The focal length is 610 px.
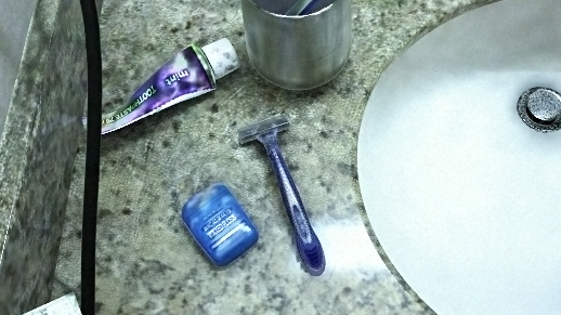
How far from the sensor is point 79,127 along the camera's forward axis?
1.662 feet

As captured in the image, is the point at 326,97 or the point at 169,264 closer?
the point at 169,264

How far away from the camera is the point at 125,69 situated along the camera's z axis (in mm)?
528

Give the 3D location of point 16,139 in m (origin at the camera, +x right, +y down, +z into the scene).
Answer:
(-0.178, -0.013, 0.421)

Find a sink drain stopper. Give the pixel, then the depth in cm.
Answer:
(543, 106), 65.1 cm

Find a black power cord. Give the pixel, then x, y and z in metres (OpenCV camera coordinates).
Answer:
[88, 0], at (-0.102, -0.084, 0.327)

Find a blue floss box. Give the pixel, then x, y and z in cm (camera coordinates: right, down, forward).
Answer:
[222, 223], at (-4.2, 4.8, 44.9)

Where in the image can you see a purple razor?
(317,261)

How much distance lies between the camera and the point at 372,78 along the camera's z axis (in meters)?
0.510

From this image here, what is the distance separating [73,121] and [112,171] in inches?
1.99

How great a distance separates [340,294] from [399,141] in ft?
0.716

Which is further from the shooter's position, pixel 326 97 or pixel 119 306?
pixel 326 97

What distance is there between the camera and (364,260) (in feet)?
1.484

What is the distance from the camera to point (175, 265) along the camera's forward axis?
460 mm

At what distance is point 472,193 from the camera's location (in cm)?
61.8

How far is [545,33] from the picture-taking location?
0.653 metres

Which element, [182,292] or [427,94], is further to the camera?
[427,94]

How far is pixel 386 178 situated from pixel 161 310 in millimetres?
249

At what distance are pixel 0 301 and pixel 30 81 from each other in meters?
0.151

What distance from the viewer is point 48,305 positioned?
1.151ft

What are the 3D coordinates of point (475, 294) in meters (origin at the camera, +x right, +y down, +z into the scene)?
(0.175, 0.123, 0.548)
